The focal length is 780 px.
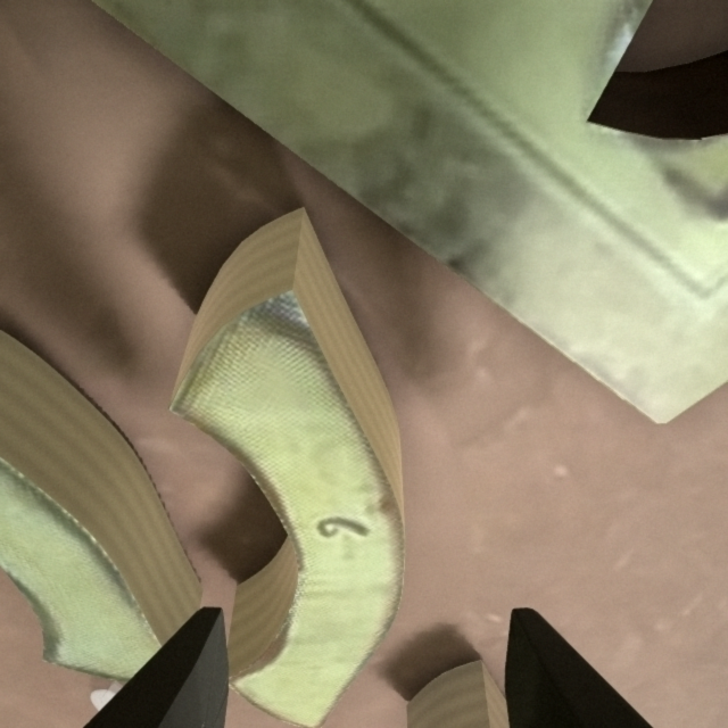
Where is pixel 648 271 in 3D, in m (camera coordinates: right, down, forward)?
(0.031, -0.010, 0.083)

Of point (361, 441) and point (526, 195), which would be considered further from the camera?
point (361, 441)

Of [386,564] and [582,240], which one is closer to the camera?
[582,240]

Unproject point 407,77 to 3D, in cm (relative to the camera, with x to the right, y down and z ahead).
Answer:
(0.4, -2.6, 7.1)

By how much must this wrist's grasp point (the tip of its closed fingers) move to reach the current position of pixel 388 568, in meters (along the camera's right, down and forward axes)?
(0.003, -0.008, 0.007)

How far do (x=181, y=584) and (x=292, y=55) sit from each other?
0.101 meters

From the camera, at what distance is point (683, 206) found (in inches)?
3.10

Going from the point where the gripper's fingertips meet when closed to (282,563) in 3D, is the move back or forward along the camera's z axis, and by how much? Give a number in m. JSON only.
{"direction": "forward", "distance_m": 0.030}

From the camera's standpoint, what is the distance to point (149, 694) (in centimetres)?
8.0

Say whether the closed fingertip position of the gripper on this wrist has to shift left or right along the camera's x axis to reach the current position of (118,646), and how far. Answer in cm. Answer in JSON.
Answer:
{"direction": "left", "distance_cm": 4.1}

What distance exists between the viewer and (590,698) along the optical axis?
0.079m

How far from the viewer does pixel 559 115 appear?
73 millimetres

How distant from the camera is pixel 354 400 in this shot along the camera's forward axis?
9.8 cm

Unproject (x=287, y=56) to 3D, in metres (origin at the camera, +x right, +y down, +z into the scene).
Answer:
(-0.007, -0.027, 0.070)

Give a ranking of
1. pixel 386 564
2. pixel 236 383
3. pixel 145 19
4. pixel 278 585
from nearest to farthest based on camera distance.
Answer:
pixel 145 19, pixel 236 383, pixel 386 564, pixel 278 585

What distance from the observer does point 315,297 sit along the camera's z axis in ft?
0.308

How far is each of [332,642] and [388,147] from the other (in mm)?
85

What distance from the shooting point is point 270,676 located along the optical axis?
0.438ft

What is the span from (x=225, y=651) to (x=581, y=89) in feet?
0.274

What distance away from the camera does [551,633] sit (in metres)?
0.095

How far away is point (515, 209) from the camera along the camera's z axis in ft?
0.259

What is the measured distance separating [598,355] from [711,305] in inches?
0.52

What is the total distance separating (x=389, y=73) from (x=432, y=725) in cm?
13.9

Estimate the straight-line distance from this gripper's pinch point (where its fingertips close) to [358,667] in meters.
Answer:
0.027

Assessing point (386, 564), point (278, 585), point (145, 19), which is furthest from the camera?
point (278, 585)

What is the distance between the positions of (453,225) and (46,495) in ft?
0.218
